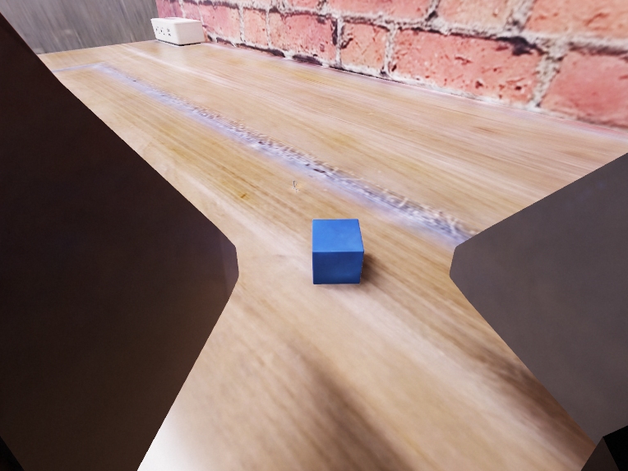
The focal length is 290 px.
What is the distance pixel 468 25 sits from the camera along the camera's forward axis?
34.4 centimetres

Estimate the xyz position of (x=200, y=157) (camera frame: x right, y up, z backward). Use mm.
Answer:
(-104, 72, -268)

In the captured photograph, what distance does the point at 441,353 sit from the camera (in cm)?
12.7

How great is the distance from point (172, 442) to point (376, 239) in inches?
5.45

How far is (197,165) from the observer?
25.6cm

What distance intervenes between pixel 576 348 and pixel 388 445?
0.246 ft

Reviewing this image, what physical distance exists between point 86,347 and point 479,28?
0.45 m

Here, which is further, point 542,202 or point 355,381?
point 355,381

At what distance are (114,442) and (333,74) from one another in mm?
538

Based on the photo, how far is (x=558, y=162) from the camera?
25.2 centimetres

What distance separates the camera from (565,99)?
0.32 meters

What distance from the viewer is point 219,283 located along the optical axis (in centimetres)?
8.1

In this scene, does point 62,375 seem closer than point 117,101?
Yes

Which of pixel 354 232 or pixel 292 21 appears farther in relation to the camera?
pixel 292 21

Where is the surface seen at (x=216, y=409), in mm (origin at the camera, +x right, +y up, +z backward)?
(-37, -67, -112)

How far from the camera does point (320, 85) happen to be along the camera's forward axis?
0.44 m

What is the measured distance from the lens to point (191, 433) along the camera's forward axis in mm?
106
